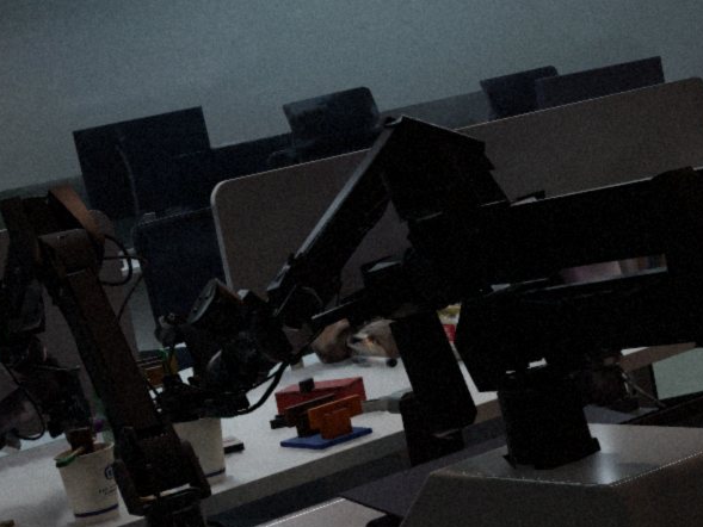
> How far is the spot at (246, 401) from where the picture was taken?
219 centimetres.
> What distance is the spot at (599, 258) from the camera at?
127 centimetres.
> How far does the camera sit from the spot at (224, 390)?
211 centimetres.
